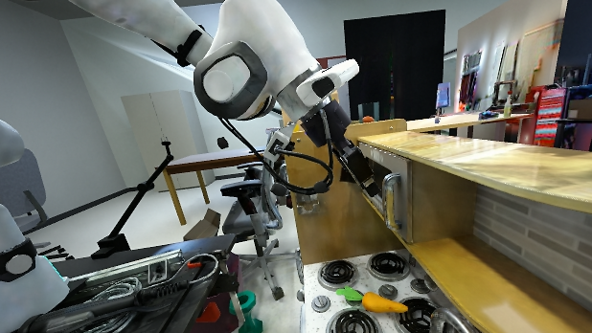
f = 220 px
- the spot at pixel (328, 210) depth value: 0.70 m
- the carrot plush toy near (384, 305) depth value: 0.49 m
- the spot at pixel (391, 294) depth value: 0.54 m
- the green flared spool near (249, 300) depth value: 1.09 m
